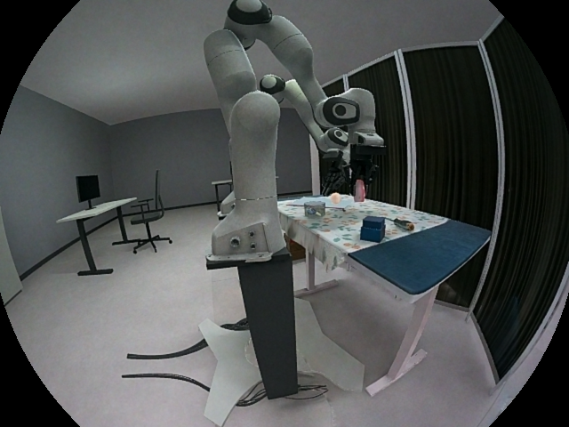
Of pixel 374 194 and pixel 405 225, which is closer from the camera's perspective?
pixel 405 225

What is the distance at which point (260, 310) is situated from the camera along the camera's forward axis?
52.0cm

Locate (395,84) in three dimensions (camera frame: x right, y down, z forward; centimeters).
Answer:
(72.2, -84.4, 100.2)

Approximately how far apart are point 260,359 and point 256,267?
37.2 cm

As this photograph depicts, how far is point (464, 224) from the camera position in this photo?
590 millimetres

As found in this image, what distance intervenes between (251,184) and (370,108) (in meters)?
0.41

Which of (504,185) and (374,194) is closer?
(504,185)

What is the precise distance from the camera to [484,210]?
74.0cm

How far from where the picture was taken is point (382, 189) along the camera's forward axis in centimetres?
131.8

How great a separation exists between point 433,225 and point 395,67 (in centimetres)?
106.7

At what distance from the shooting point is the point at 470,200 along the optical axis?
803mm

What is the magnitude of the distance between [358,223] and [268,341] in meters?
0.52

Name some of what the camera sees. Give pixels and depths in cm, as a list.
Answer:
- blue box [376, 228]: 53.1 cm

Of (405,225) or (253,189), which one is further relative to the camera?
(405,225)

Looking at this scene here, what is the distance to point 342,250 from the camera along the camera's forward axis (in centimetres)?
51.4

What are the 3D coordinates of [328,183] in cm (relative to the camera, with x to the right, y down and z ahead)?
(19.6, -13.2, 88.4)

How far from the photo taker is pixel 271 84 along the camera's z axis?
0.79 metres

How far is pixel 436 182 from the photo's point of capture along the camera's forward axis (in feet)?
3.13
